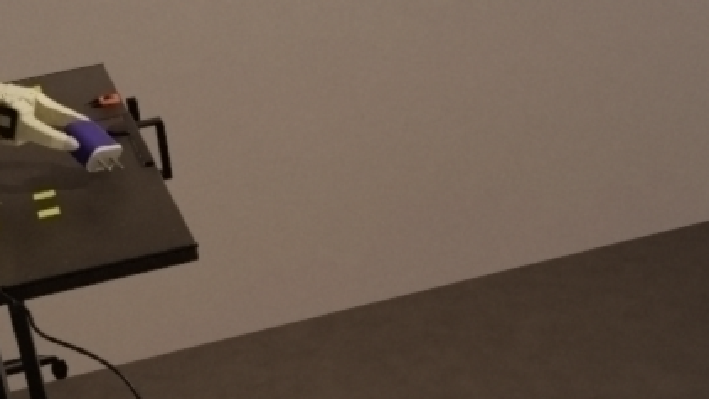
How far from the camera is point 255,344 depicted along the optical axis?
6.114 feet

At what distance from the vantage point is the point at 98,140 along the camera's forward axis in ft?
2.766

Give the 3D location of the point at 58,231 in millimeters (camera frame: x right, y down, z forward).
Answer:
(-265, 30, 762)

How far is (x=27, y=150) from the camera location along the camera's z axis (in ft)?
3.109

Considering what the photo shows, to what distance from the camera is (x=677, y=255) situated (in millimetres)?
2118

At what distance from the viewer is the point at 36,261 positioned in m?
0.713

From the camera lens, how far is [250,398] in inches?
67.18

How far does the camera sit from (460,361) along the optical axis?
70.70 inches

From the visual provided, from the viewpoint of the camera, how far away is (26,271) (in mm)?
699

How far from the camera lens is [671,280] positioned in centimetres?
202.7
